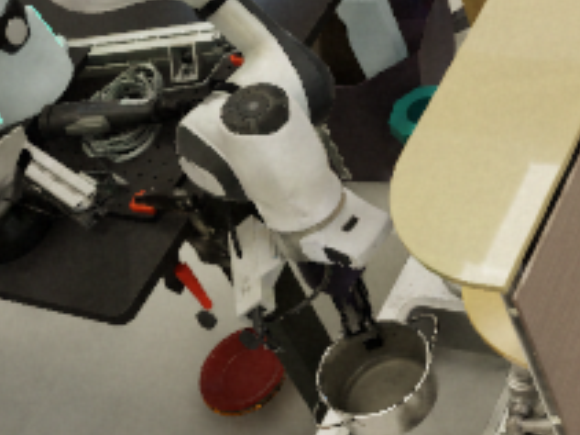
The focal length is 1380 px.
depth of the silver metal pot at (344, 373):
1.56 m
real distance the packing paper at (375, 28) to the point at (1, 273):
0.93 m
the point at (1, 273) camera depth:
1.78 m
depth diff the packing paper at (375, 28) - the point at (86, 257):
0.70 m
